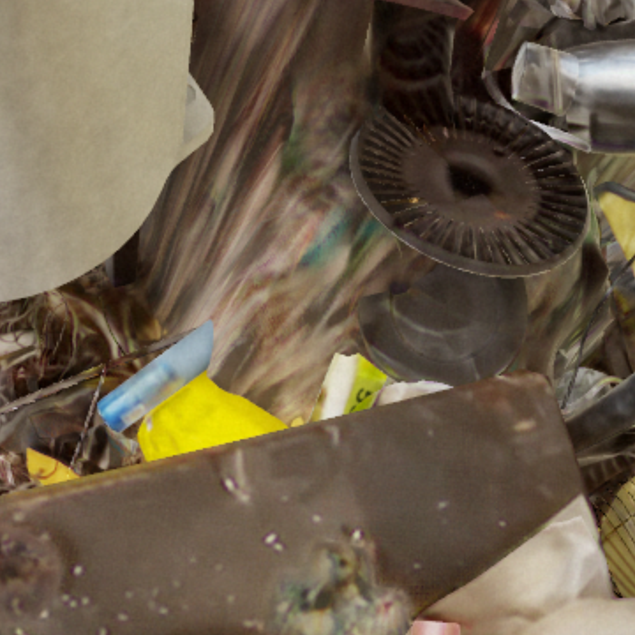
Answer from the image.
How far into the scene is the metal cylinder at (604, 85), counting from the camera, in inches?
Approximately 17.8 inches.

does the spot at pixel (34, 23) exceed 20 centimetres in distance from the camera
No.

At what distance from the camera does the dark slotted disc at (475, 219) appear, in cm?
Approximately 44.9 centimetres.

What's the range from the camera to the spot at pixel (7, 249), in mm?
Approximately 180 millimetres.

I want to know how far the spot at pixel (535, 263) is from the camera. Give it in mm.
Approximately 412 millimetres.

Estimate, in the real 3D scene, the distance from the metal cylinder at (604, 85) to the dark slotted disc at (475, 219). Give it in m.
Approximately 0.181 metres.

